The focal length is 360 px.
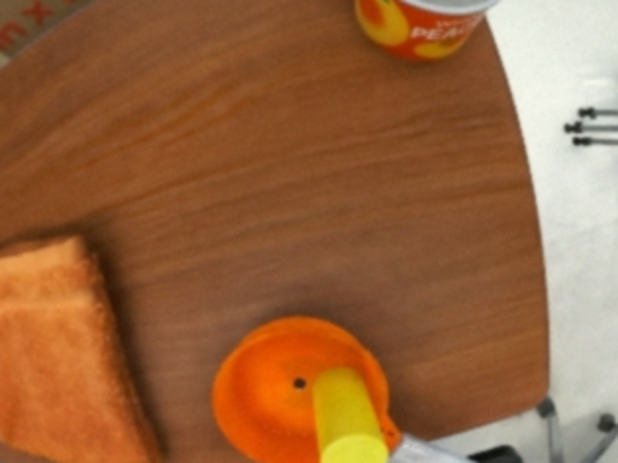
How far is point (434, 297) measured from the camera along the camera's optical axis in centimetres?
18.5

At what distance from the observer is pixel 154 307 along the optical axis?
7.81 inches

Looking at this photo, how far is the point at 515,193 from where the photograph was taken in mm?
176

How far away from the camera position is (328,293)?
189 millimetres

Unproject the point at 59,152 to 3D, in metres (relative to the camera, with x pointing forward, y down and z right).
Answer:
(0.196, -0.056, -0.164)

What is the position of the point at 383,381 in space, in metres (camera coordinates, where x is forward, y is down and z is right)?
(0.163, 0.073, 0.036)

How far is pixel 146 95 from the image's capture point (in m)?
0.188

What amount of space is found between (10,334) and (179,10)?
0.235 m

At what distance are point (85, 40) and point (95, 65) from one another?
25 millimetres

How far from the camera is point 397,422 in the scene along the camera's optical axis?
19.3 cm

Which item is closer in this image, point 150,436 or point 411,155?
point 411,155

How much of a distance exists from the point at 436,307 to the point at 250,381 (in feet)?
0.366

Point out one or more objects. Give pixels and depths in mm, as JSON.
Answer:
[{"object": "orange toy frying pan", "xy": [254, 407], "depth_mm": 189}, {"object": "yellow block", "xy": [336, 407], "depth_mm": 150}, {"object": "orange folded towel", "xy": [71, 412], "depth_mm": 190}]

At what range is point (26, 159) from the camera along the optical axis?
7.83 inches

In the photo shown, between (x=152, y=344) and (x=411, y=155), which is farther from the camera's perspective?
(x=152, y=344)

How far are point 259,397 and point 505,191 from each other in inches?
7.07

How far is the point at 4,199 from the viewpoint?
203 mm
